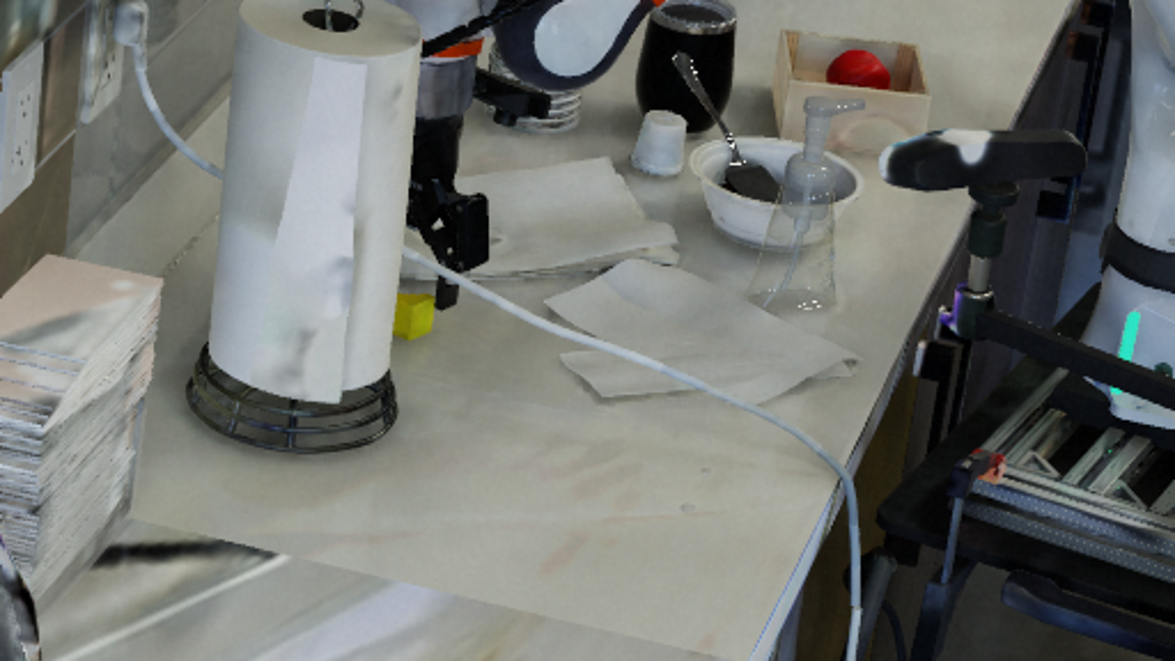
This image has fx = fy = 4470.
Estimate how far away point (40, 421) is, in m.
3.050
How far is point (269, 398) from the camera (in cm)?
351.8
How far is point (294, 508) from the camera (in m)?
3.355
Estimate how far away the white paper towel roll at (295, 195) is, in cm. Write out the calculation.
Physical size ~ 13.9 cm
Opposite edges: (222, 189), (405, 206)
Size in pixels = sqrt((405 - 222)**2 + (206 - 189)**2) = 184 px
Distance = focal length * physical size / size in pixels = 4470 * 13.9 / 184 = 337.7 cm
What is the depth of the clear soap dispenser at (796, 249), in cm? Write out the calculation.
Physical size ~ 6.3 cm
Opposite edges: (762, 243), (834, 257)
Size in pixels = sqrt((834 - 762)**2 + (257 - 243)**2) = 73 px
Distance = focal length * physical size / size in pixels = 4470 * 6.3 / 73 = 385.8 cm
